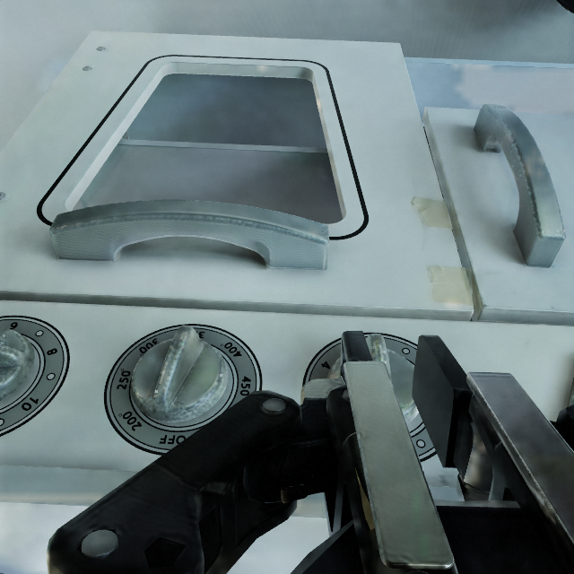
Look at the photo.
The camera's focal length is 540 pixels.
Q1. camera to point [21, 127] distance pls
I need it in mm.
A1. About 329 mm

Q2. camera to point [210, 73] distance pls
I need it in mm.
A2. About 405 mm

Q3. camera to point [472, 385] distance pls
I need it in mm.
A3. About 114 mm

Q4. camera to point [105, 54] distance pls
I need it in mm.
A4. About 406 mm

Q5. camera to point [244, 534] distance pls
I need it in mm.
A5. About 111 mm

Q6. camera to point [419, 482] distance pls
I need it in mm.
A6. About 82 mm

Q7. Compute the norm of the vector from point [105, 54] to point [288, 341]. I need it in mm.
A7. About 305 mm

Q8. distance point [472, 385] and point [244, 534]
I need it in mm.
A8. About 57 mm

